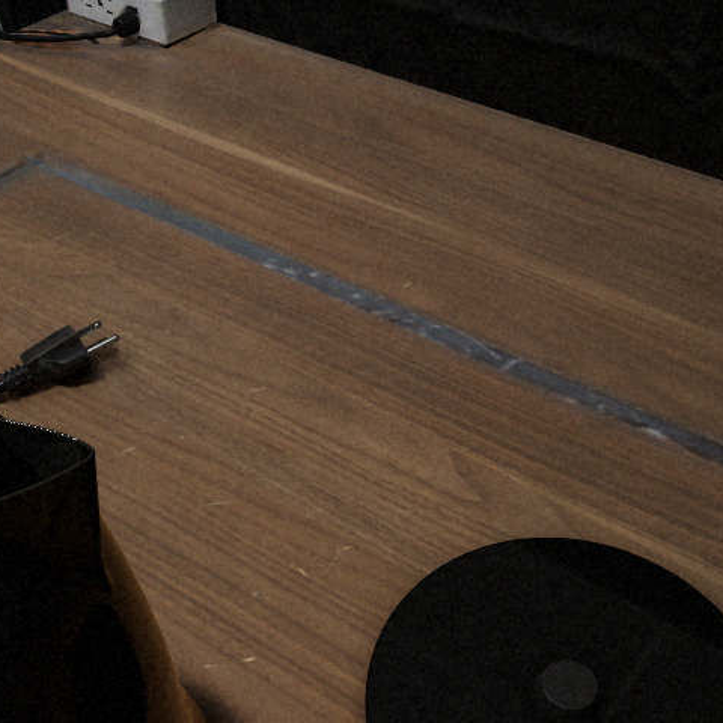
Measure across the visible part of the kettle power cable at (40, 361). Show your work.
True span: about 2.4 cm
Opposite edges: (33, 346), (51, 382)
Span in pixels = sqrt((51 - 33)^2 + (382 - 346)^2) = 40 px
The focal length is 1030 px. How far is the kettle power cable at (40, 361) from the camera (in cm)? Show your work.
Depth = focal length * true span / span in pixels = 1030 * 2.4 / 40 = 61.8 cm
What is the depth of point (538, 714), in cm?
44.2
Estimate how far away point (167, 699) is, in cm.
36.1
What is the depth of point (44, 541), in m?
0.290
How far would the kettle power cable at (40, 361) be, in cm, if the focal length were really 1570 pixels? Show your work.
Depth = focal length * true span / span in pixels = 1570 * 2.4 / 40 = 94.2 cm
